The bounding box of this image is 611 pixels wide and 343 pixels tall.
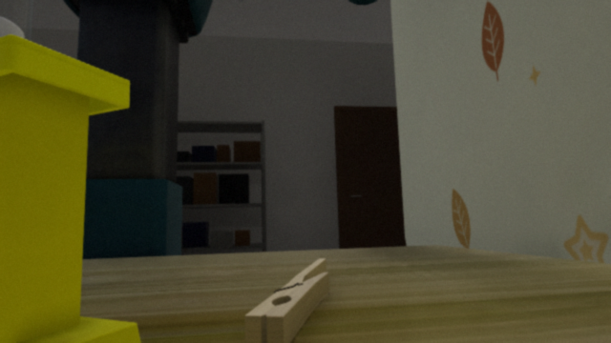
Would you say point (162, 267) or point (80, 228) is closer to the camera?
point (80, 228)

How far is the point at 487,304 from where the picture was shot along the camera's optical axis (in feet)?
0.594

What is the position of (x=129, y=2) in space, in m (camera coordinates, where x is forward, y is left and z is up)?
(0.551, 0.264, 0.254)

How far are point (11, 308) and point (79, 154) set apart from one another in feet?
0.145

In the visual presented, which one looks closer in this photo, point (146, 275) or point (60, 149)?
point (60, 149)

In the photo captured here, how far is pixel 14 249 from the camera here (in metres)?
0.093

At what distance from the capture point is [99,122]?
1.714ft

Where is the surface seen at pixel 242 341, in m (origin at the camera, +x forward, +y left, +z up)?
(0.136, 0.023, -0.063)

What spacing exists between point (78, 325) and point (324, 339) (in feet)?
0.263

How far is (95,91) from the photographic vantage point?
0.104 meters

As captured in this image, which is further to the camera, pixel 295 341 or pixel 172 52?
pixel 172 52

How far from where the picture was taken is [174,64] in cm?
62.2

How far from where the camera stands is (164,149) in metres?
0.550

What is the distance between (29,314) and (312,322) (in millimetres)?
102

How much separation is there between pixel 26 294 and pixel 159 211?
43.8 cm

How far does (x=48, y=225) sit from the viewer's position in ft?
0.333

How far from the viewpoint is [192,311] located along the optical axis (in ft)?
0.605
